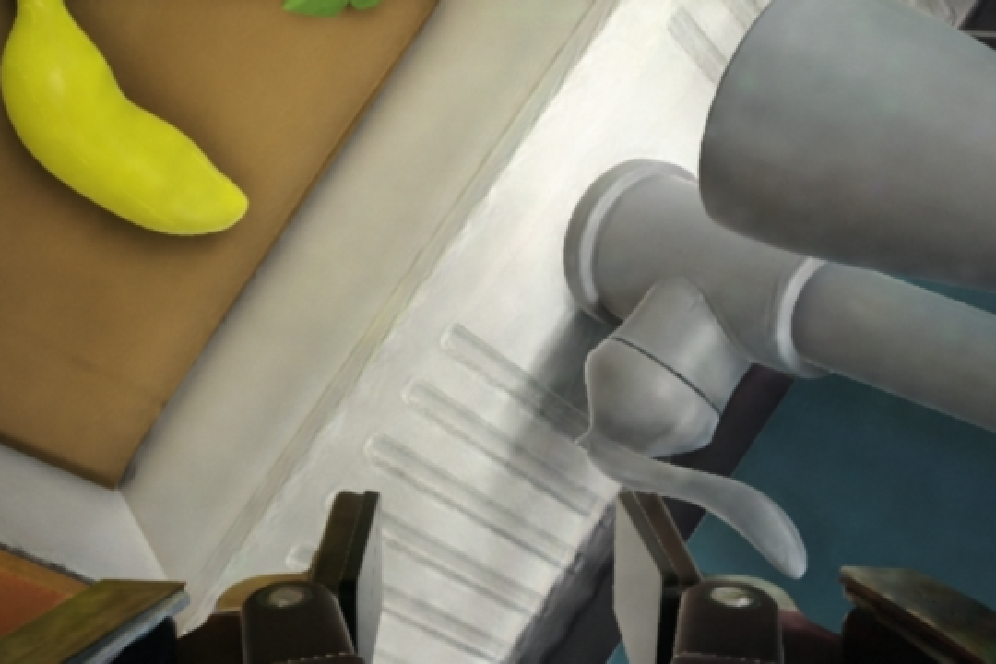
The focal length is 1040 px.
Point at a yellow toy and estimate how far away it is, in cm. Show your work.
Location: (47, 74)
Opposite edges: (9, 37), (194, 233)
Apparent span = sqrt((194 - 9)^2 + (233 - 37)^2) = 270 px
Physical span: about 7.3 cm
Depth = focal length * physical span / apparent span = 1040 * 7.3 / 270 = 28.1 cm
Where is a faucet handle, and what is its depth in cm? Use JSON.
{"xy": [653, 399], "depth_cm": 25.3}
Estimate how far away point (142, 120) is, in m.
0.290
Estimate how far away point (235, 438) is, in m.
0.318
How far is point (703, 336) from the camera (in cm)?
25.7
